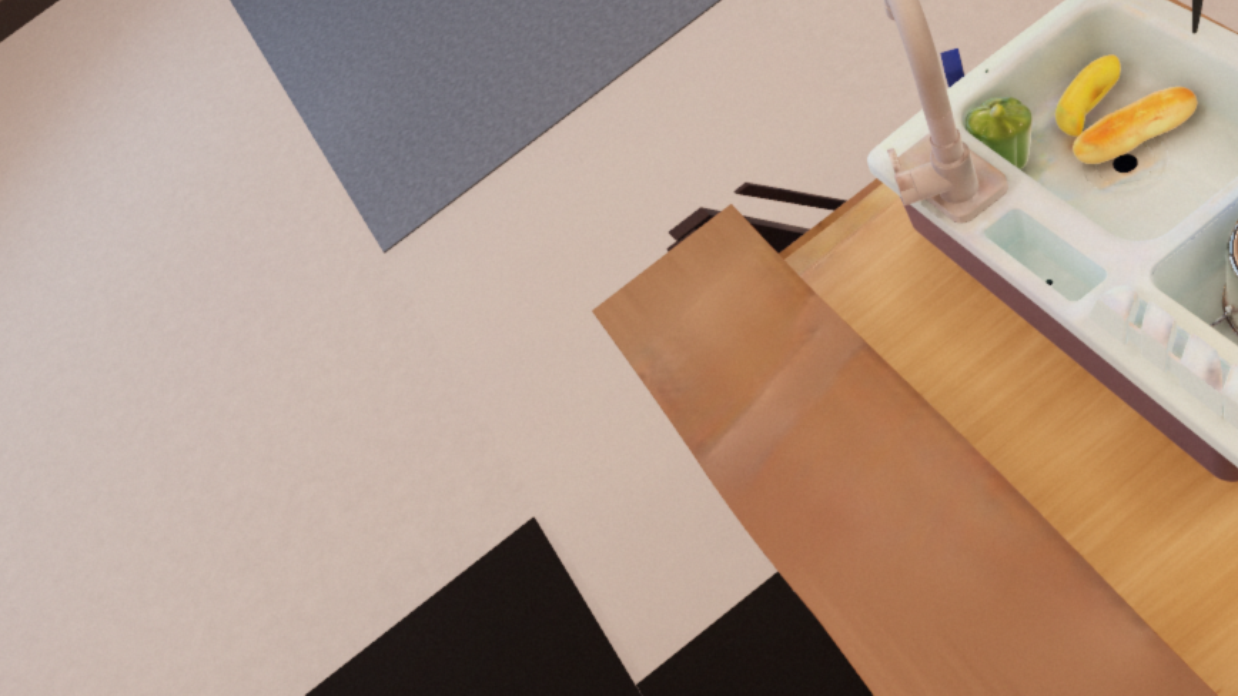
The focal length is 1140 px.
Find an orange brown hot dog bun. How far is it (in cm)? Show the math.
Pixel: (1086, 149)
Edge pixels: (1074, 155), (1195, 94)
Span in the image = √((1195 - 1074)² + (155 - 94)²) = 136 px
Actual span ≈ 9.9 cm
Depth = focal length · actual span / span in the image = 1140 · 9.9 / 136 = 83.0 cm
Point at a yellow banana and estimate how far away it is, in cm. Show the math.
Pixel: (1081, 89)
Edge pixels: (1061, 129), (1113, 54)
Span in the image = √((1113 - 1061)² + (129 - 54)²) = 91 px
Actual span ≈ 7.8 cm
Depth = focal length · actual span / span in the image = 1140 · 7.8 / 91 = 97.7 cm
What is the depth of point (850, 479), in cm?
75.9
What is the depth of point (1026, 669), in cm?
65.0
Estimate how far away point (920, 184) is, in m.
0.826
